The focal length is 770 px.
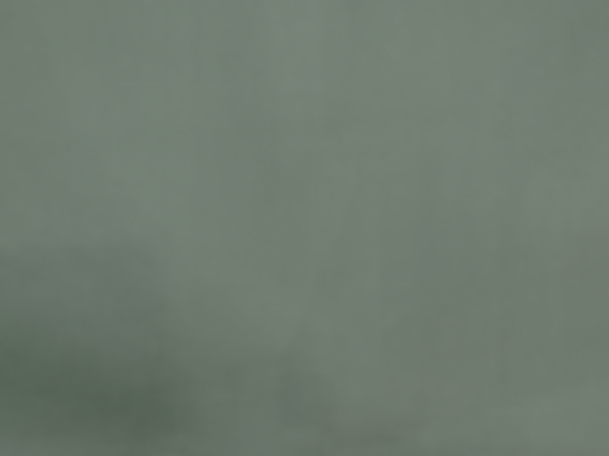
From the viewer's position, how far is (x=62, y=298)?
9.9 centimetres

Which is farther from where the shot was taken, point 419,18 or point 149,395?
point 149,395

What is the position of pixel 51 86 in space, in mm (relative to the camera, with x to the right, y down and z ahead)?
(-27, -15, 84)

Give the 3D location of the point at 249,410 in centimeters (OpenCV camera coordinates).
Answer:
(-0.8, 2.6, 11.0)

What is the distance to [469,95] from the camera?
0.09 m

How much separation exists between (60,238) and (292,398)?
0.04m

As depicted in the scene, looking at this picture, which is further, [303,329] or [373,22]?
[303,329]

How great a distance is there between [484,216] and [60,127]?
0.05 m

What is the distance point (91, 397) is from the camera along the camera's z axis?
10.8cm

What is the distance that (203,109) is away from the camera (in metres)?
0.09

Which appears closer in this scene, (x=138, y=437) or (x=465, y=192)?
(x=465, y=192)

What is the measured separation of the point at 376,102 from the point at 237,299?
0.03 m

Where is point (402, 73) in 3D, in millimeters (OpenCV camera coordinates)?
(11, -17, 84)

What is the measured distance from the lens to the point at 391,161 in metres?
0.09

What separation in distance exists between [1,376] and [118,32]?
53 mm

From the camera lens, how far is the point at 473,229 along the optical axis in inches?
3.74

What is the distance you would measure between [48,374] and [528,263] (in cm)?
6.6

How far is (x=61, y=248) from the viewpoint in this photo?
0.10 m

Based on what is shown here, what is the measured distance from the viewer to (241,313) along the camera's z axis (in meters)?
0.10

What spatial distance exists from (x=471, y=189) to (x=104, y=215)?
0.04 m

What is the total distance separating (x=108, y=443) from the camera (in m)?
0.11
